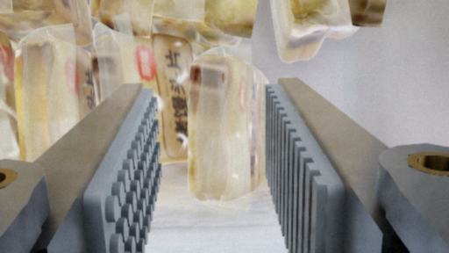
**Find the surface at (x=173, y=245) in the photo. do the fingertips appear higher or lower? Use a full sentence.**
The fingertips are higher in the photo.

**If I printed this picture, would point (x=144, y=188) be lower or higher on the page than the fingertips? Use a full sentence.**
In the picture, point (x=144, y=188) appears lower than the fingertips.

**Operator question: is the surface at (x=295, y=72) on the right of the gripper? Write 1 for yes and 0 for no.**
1

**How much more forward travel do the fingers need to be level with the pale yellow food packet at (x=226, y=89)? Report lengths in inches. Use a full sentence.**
Along the gripper's pointing direction, the pale yellow food packet at (x=226, y=89) lies ahead of the fingertips by 2.4 inches.

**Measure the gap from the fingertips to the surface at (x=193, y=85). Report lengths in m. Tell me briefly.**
The surface at (x=193, y=85) lies roughly 0.065 metres from the fingertips.

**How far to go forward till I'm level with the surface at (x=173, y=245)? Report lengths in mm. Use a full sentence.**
Ignoring sideways offset, the surface at (x=173, y=245) is ahead of the fingertips along the gripper's axis by 35 millimetres.

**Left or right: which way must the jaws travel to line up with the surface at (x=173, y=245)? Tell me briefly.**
The surface at (x=173, y=245) is positioned to the gripper's left.

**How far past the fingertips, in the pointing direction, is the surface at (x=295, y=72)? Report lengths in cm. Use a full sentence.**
Looking down the gripper's axis, the fingertips are behind the surface at (x=295, y=72) by 13.2 centimetres.

